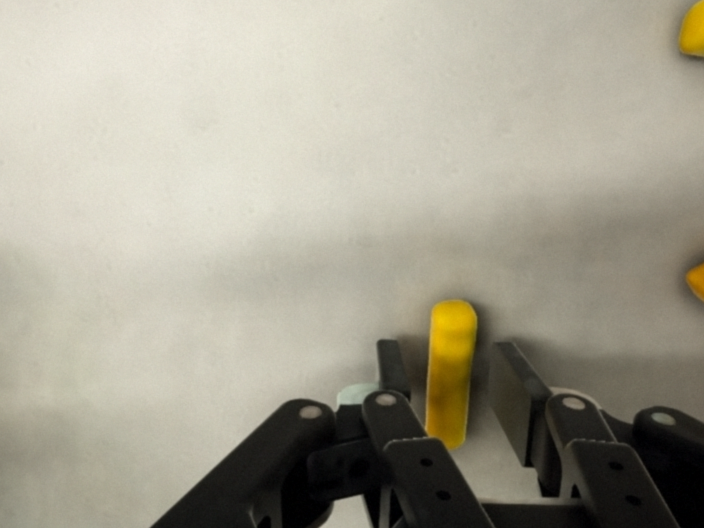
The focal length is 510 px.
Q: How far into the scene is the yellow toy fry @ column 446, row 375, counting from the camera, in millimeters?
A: 167 mm
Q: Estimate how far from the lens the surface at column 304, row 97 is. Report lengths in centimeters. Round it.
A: 16 cm
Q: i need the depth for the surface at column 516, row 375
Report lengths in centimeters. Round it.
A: 15 cm
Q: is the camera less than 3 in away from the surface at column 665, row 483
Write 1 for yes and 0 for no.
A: 0
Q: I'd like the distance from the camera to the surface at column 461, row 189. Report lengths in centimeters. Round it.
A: 16 cm
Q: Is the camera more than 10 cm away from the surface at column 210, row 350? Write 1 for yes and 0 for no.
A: 1
